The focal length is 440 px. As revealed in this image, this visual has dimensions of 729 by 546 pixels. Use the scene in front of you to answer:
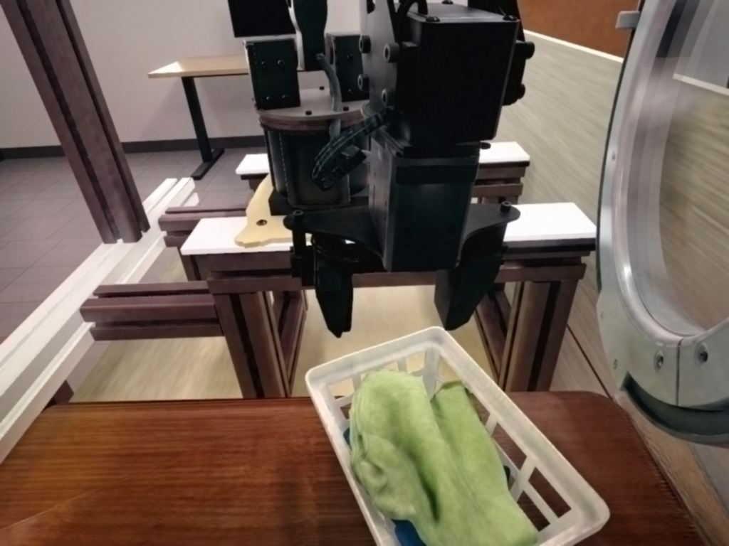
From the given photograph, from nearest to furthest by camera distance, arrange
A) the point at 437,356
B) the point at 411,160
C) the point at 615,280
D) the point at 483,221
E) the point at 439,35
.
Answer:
1. the point at 439,35
2. the point at 411,160
3. the point at 483,221
4. the point at 615,280
5. the point at 437,356

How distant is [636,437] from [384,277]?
0.210 meters

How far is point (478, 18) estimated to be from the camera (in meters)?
0.122

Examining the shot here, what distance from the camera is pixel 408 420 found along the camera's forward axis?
247mm

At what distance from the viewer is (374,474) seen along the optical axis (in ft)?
0.681

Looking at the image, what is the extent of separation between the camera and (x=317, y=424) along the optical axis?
0.317 metres

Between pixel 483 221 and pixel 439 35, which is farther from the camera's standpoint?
pixel 483 221

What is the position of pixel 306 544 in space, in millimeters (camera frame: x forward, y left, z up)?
(249, 33, -154)

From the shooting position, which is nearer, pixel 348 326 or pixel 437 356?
pixel 348 326

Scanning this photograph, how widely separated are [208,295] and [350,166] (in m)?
0.275

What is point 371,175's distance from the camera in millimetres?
180

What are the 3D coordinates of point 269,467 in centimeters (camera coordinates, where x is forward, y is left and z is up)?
(29.0, 6.3, -12.8)

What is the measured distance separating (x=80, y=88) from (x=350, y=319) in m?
0.372

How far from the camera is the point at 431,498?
22.4cm

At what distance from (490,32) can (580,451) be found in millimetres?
271

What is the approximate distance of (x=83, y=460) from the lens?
11.87 inches

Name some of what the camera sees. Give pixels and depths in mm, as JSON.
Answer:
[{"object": "white plastic basket", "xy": [577, 488], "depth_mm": 210}, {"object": "green cloth", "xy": [422, 463], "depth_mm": 237}]

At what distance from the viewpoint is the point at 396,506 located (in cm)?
20.2
